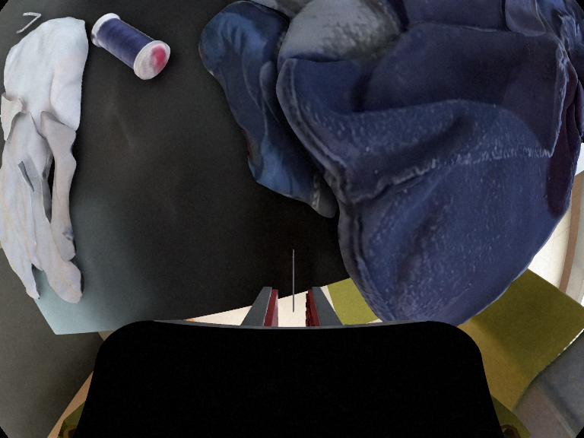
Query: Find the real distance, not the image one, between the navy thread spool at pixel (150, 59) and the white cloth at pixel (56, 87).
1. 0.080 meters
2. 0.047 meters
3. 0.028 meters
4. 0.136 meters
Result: 1
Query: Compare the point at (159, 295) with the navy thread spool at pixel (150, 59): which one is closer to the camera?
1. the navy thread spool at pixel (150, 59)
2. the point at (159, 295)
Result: 1
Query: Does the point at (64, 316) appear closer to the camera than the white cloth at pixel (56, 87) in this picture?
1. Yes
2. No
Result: 2
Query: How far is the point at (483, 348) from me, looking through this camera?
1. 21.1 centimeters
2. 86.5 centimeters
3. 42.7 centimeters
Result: 1
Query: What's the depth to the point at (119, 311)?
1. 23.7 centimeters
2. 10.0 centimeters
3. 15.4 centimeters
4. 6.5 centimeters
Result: 3
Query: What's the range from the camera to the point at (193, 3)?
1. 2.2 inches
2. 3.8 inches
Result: 2
